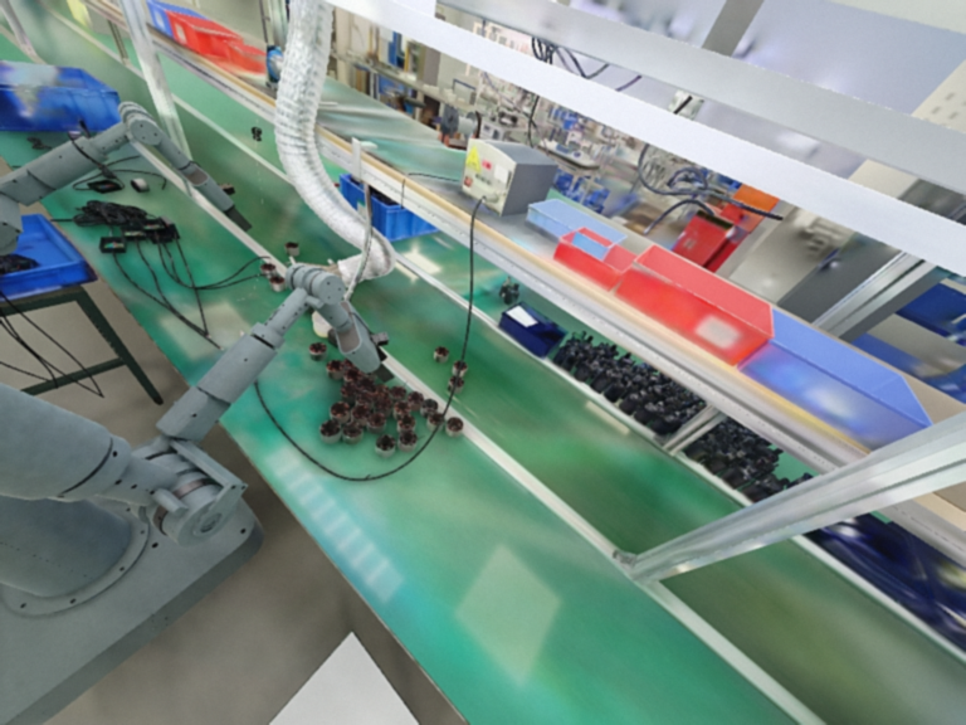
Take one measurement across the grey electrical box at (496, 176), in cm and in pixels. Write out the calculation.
Actual size ≈ 18.0 cm
Opposite edges: (463, 170), (549, 187)
Size in pixels = √((549 − 463)² + (187 − 170)²) = 88 px
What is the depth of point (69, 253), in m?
1.079
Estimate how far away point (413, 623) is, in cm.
56.2
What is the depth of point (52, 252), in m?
1.101
